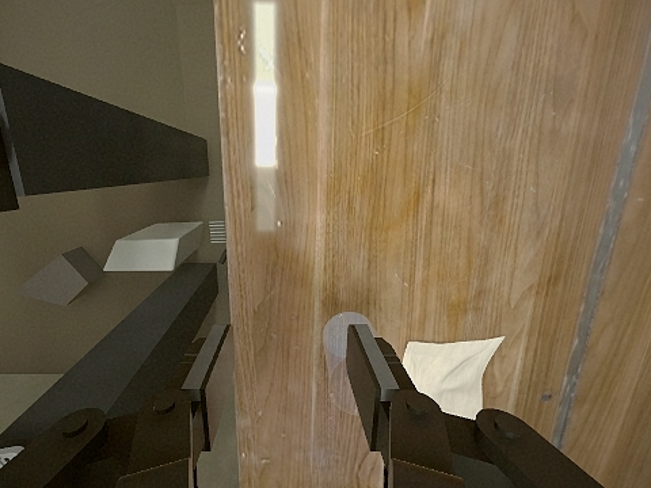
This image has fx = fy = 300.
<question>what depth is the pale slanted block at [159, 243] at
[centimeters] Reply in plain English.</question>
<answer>From where the picture was taken, the pale slanted block at [159, 243] is about 87.0 cm away.</answer>
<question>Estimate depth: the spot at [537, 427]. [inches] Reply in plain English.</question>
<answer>The z-distance from the camera to the spot at [537, 427] is 18.9 in.</answer>
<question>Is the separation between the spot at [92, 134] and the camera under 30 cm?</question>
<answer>No.</answer>
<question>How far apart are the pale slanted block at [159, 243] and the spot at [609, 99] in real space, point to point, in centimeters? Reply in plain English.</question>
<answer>In the real scene, the pale slanted block at [159, 243] and the spot at [609, 99] are separated by 98.5 cm, point to point.</answer>
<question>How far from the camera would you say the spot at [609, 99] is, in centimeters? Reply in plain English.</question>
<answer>The estimated depth of the spot at [609, 99] from the camera is 36.9 cm.</answer>
